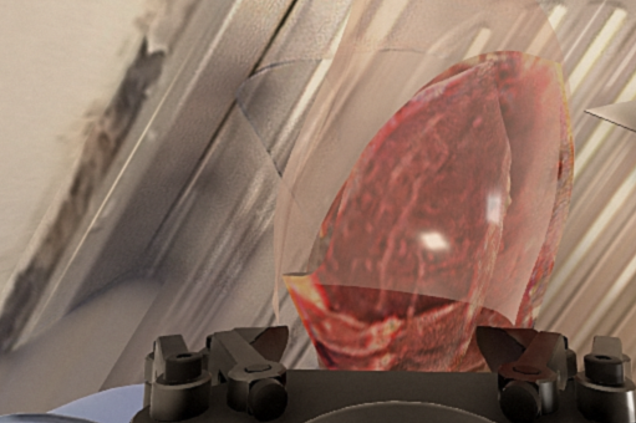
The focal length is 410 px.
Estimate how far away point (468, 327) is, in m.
0.175
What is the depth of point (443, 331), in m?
0.176
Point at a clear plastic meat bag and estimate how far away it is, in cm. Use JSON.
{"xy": [380, 203], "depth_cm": 15.8}
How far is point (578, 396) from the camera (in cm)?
7.5
